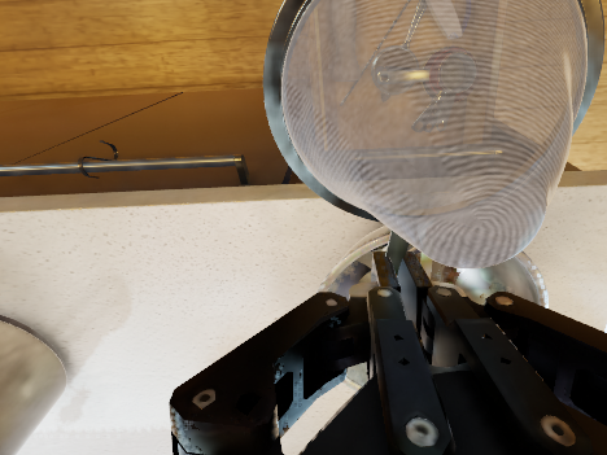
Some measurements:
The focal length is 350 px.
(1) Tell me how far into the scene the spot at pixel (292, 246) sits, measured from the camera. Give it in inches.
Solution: 14.3 inches.
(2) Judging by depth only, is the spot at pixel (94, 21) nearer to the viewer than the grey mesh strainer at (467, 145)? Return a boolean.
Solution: False
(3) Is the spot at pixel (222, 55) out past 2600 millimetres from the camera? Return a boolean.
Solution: False
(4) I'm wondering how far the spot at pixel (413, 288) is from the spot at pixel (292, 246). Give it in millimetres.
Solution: 234 millimetres.
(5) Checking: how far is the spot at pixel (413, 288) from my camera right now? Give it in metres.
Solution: 0.136 metres.
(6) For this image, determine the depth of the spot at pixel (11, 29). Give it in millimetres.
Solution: 1145 millimetres.
